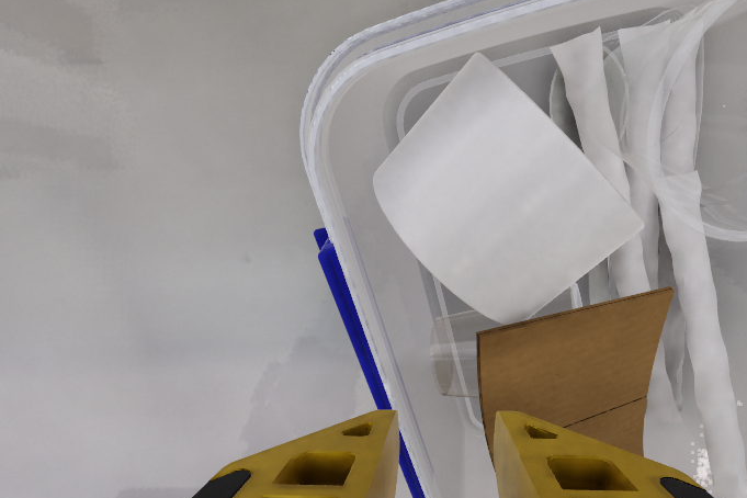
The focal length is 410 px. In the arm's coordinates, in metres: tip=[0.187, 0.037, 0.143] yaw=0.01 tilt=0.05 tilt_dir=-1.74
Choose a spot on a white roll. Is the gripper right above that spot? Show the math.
White roll: pixel (477, 235)
Going straight down, the gripper lands at: (444, 264)
Gap right in the image ≈ 0.006 m
Gap up in the image ≈ 0.040 m
Image right, in the arm's axes = (cos(yaw), sin(yaw)) = (cos(0.01), sin(0.01)) = (1.000, 0.010)
Image up, in the arm's axes = (-sin(yaw), cos(yaw)) = (-0.010, 1.000)
Move = gap right × image right + gap up × image up = 0.006 × (1.000, 0.010) + 0.040 × (-0.010, 1.000) = (0.006, 0.040) m
Goal = tip + move = (0.187, 0.037) + (0.006, 0.040) = (0.193, 0.077) m
Length of the move = √(0.006² + 0.040²) = 0.040 m
Lined up (within 0.02 m)? 0.040 ≥ 0.02, so no
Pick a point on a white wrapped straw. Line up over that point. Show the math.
White wrapped straw: pixel (703, 297)
Going straight down, the gripper lands at: (444, 264)
Gap right in the image ≈ 0.083 m
Gap up in the image ≈ 0.005 m, after correcting for the viewing angle (in raw pixels, the point is below the landing spot)
Image right, in the arm's axes = (cos(yaw), sin(yaw)) = (cos(0.01), sin(0.01)) = (1.000, 0.010)
Image up, in the arm's axes = (-sin(yaw), cos(yaw)) = (-0.010, 1.000)
Move = gap right × image right + gap up × image up = 0.083 × (1.000, 0.010) + 0.005 × (-0.010, 1.000) = (0.083, 0.006) m
Goal = tip + move = (0.187, 0.037) + (0.083, 0.006) = (0.270, 0.043) m
Length of the move = √(0.083² + 0.006²) = 0.083 m
Lined up before moving (within 0.02 m)? 0.083 ≥ 0.02, so no
